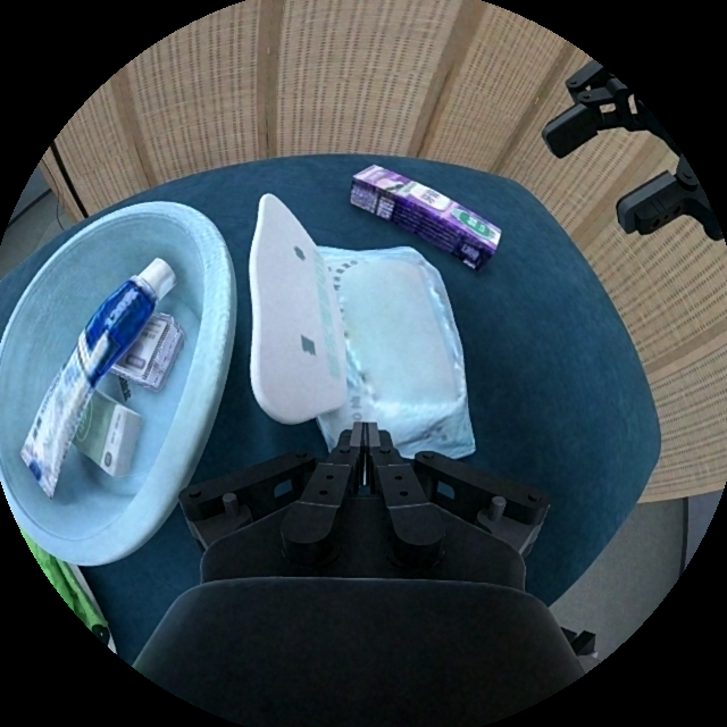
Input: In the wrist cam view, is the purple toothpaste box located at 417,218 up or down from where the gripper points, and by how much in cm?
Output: up 19.3
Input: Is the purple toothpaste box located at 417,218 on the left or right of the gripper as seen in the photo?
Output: right
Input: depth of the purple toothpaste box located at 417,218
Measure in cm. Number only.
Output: 26.3
